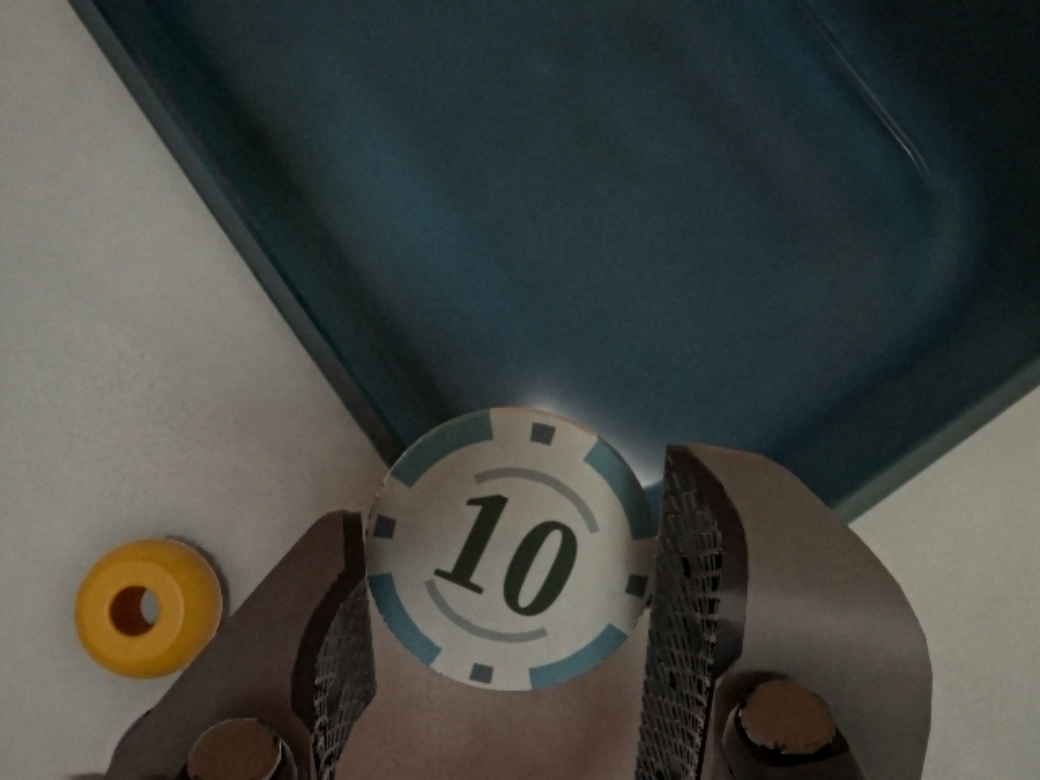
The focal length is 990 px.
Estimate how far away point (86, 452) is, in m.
0.24
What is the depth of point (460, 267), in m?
0.24
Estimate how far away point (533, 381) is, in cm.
23.8
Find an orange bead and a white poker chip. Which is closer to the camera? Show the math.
Orange bead: at (171, 641), depth ≈ 21.4 cm
White poker chip: at (483, 506), depth ≈ 13.7 cm
Comparison: 13.7 < 21.4
Closer: white poker chip
